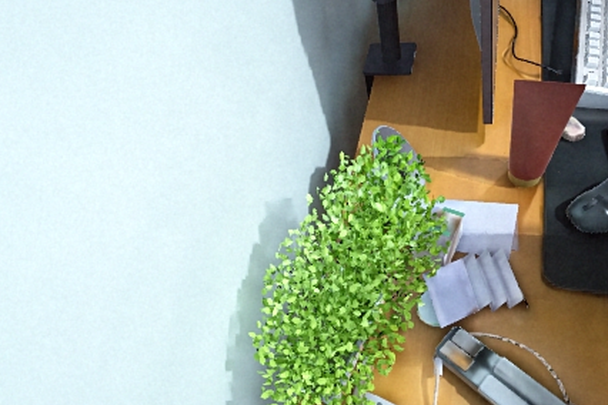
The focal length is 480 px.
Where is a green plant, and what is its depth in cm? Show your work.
Location: (336, 337)
Edge pixels: (281, 253), (410, 316)
Span in the image = sqrt((410 - 281)^2 + (316 - 253)^2) = 144 px
Physical span ≈ 15.2 cm
Distance from the camera = focal length * physical span / span in the image = 480 * 15.2 / 144 = 50.7 cm
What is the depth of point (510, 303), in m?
0.578
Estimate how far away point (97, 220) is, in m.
0.342
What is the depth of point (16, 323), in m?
0.286
